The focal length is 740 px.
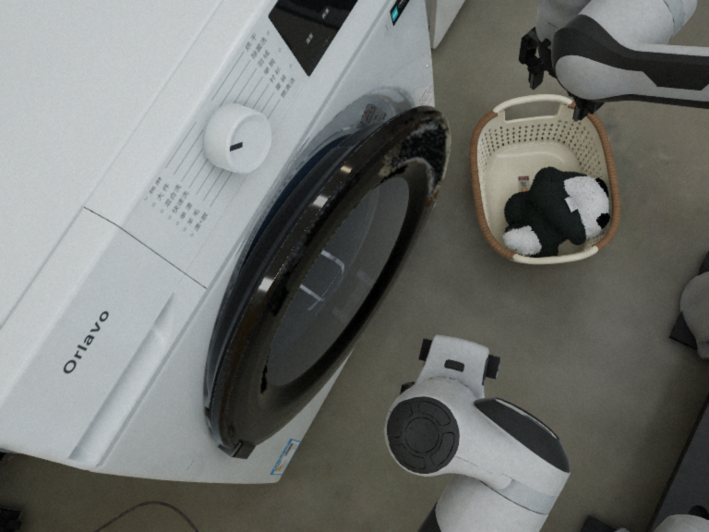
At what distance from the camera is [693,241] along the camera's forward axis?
1.306 meters

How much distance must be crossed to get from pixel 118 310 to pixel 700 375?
102.4 cm

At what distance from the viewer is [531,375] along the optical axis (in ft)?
4.176

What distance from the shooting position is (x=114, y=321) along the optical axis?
58.1cm

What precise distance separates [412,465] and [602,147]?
2.598 ft

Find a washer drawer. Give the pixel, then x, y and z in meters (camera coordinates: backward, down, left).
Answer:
(92, 314), at (-0.560, 0.037, 0.199)

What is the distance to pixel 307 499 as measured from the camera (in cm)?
125.8

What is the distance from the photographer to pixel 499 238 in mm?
1340

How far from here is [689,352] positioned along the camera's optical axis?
49.34 inches

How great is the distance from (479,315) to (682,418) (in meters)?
0.373

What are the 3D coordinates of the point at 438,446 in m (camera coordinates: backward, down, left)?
(-0.663, 0.162, -0.076)

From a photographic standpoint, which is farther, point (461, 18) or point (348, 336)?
point (461, 18)

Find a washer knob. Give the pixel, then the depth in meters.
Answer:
[237, 133], 0.577 meters

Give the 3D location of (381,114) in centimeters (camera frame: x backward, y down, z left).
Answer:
(-89.4, -18.3, -3.3)

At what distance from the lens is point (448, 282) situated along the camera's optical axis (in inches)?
52.66

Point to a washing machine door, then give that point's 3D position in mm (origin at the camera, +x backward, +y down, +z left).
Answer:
[335, 245], at (-793, -22, 20)

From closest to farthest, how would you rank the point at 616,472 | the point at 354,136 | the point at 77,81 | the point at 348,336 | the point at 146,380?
the point at 77,81 → the point at 146,380 → the point at 354,136 → the point at 348,336 → the point at 616,472

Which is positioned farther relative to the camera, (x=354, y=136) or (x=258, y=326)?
(x=354, y=136)

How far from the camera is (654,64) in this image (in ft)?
2.424

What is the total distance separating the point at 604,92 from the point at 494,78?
0.664 meters
